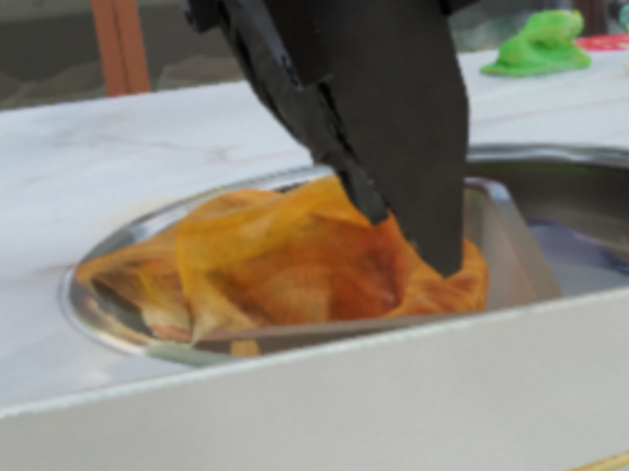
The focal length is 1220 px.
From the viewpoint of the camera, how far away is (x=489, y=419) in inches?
14.17

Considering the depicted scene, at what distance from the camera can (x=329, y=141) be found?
0.292 meters

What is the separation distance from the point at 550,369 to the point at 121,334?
0.874 feet

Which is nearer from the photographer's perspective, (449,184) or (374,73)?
(374,73)

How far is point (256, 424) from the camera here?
13.73 inches

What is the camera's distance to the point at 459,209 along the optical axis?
247 mm

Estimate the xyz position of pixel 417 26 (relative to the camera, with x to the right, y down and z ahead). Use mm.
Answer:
(19, -38, 220)

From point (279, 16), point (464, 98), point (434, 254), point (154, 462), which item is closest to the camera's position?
point (279, 16)

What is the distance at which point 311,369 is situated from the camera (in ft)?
1.154

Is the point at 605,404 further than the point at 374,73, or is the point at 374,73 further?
the point at 605,404

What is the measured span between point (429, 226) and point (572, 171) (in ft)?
1.932

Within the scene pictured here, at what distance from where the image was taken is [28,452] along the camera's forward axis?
0.339 metres

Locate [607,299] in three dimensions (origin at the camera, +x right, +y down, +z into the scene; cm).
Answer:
(9.0, 2.0, 36.7)

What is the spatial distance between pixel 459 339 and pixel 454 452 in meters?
0.033

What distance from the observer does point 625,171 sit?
0.784 meters

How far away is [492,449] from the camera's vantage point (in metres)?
0.360
